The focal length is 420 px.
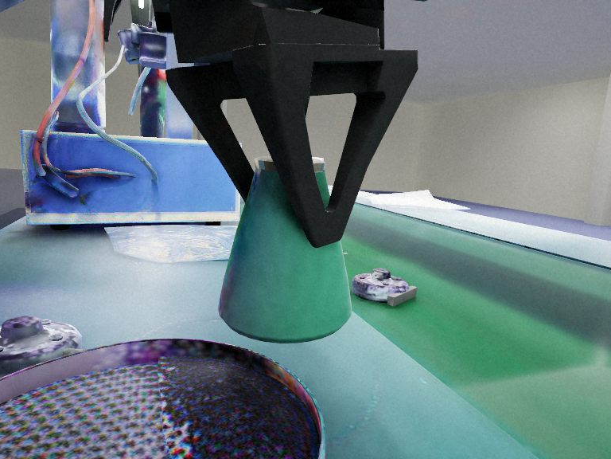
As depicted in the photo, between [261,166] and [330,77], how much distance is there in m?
0.050

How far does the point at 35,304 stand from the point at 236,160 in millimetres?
211

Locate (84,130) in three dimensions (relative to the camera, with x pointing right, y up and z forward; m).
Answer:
(-0.308, 0.139, 0.605)

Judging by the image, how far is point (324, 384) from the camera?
8.63 inches

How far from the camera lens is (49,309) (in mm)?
297

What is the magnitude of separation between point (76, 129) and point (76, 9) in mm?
156

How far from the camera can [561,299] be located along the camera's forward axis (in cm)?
40.6

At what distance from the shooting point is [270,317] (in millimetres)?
168

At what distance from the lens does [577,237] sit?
0.871 meters

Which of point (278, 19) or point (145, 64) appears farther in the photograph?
point (145, 64)

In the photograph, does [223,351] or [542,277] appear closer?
[223,351]

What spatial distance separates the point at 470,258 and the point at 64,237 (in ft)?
1.731

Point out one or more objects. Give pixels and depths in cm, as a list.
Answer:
- grey-blue hose [124, 147]: 47.0 cm
- white sheets [410, 198]: 157.9 cm
- dark blue rounded bar [73, 190]: 51.5 cm

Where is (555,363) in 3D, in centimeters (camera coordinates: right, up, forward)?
(16.1, -8.6, 26.0)

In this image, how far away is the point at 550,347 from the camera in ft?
0.940

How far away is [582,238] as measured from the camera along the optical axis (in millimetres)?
851

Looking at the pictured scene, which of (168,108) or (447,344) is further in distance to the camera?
(168,108)

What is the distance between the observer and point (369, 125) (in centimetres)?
15.7
